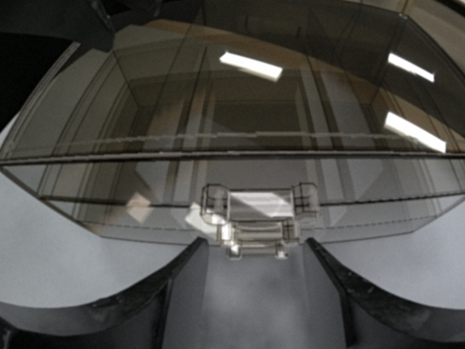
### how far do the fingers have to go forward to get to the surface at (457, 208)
Still 25 millimetres.

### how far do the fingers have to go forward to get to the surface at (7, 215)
Still 9 millimetres.

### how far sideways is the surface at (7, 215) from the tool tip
268 millimetres left.

